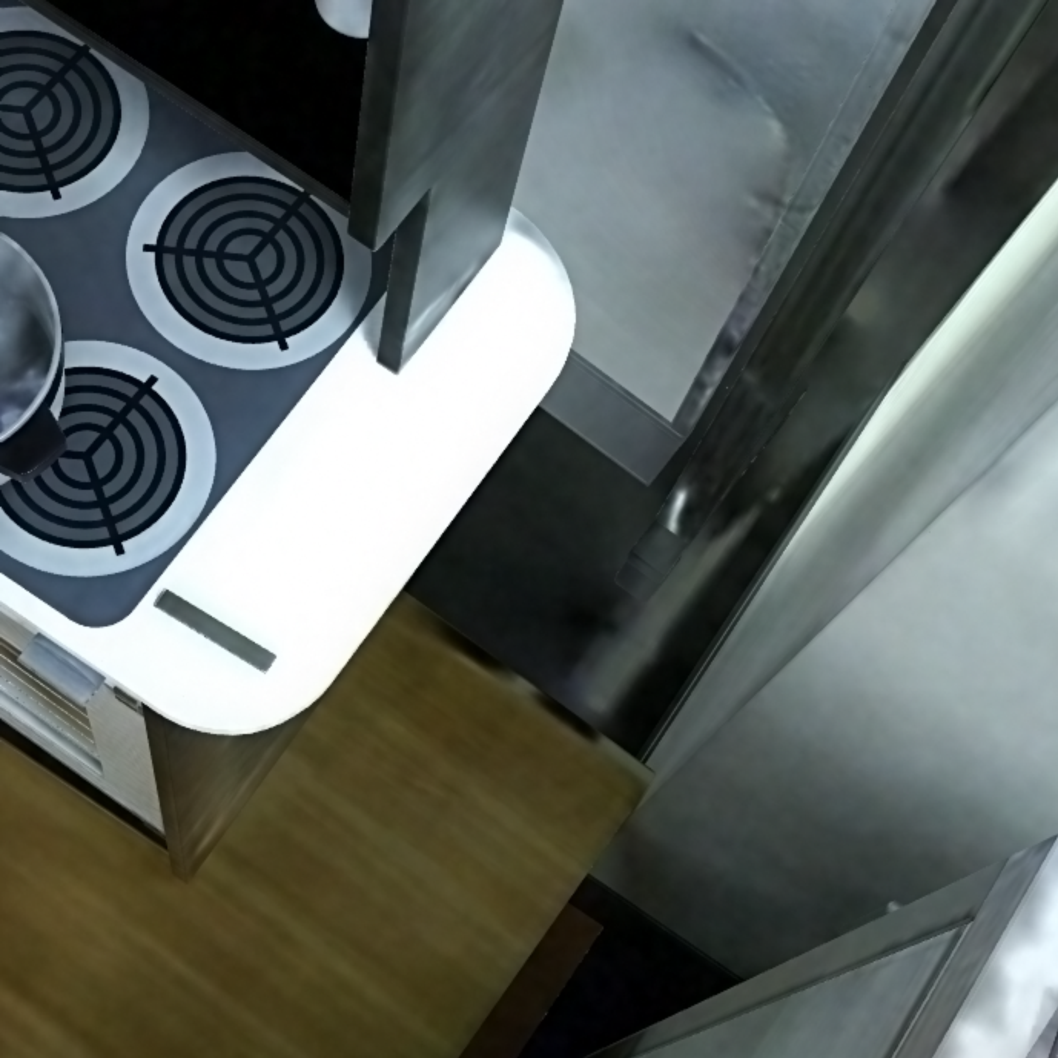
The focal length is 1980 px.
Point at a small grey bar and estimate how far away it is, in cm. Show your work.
Location: (211, 628)
Edge pixels: (158, 596), (271, 665)
Size in pixels = sqrt((271 - 158)^2 + (665 - 596)^2) = 132 px
Real size ≈ 6.0 cm
Distance = focal length * real size / size in pixels = 1980 * 6.0 / 132 = 90.0 cm
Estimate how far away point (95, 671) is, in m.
0.934
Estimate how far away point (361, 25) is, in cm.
76.1
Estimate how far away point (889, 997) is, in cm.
80.0
